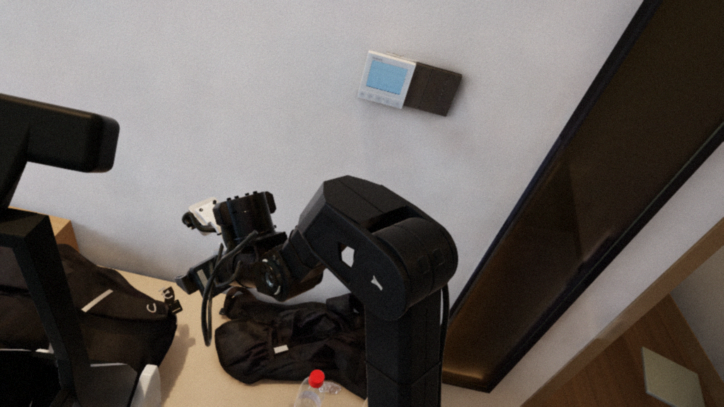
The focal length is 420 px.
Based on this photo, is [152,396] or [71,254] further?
[71,254]

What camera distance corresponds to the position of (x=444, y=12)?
68.8 cm

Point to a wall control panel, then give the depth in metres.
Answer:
[380,79], 0.754 metres

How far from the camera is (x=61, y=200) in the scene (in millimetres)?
1045

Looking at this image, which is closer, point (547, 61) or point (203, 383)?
point (547, 61)

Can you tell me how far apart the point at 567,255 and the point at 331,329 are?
613 mm

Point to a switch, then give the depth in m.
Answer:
[425, 71], 0.740 m

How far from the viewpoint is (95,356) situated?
2.761 ft

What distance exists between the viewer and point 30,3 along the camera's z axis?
743 mm

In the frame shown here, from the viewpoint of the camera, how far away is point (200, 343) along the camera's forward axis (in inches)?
42.97

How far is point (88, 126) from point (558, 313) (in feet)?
3.811

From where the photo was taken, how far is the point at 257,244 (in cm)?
50.0

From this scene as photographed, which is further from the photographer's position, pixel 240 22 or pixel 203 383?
pixel 203 383

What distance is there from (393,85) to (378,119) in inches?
3.26

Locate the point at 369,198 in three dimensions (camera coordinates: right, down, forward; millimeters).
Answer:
(6, -5, 364)

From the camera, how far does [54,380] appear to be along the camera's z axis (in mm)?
386

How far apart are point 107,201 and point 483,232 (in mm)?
920

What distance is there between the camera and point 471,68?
74.1 centimetres

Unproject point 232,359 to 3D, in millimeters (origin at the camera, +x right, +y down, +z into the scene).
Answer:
(-317, 383, 1025)
